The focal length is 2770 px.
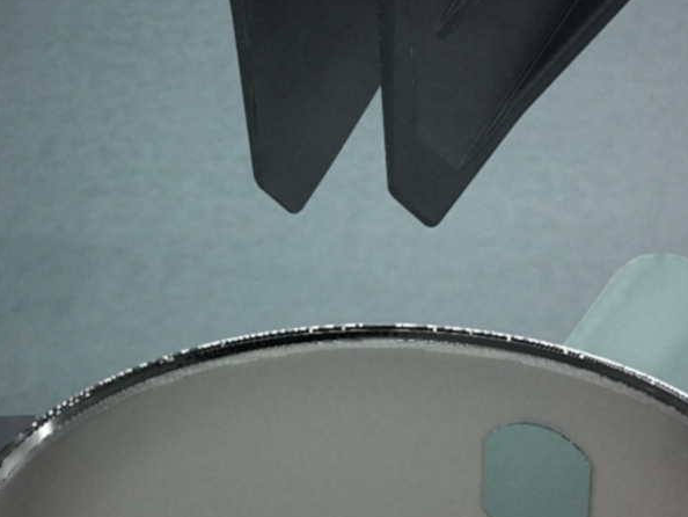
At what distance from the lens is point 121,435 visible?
1.934 ft

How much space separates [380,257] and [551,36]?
188.1 cm

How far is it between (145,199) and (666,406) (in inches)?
76.72

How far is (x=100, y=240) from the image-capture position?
2444 mm

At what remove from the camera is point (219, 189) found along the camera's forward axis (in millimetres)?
2530

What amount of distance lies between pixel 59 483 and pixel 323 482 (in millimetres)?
69

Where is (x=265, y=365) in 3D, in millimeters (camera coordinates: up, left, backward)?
(-23, 17, -603)

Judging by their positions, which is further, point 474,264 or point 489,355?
point 474,264

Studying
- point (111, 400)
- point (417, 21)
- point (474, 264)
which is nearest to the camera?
point (417, 21)

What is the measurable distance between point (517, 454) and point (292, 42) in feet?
0.35

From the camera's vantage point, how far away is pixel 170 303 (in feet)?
7.70

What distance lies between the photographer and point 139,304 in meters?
2.34

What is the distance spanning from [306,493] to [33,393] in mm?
1615

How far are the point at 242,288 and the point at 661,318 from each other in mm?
1726

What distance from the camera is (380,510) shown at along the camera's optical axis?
0.62 m

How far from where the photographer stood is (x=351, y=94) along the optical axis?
58.2 centimetres

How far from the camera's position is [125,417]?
23.17 inches

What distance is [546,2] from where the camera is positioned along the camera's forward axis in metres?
0.54

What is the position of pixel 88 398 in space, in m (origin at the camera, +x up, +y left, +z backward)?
(-0.029, 0.053, -0.580)

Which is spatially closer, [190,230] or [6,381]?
[6,381]

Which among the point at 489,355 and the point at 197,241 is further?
the point at 197,241

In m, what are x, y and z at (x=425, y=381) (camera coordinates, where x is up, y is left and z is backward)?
(-0.027, -0.018, -0.608)

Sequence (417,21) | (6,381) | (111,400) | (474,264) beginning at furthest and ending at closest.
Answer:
(474,264)
(6,381)
(111,400)
(417,21)
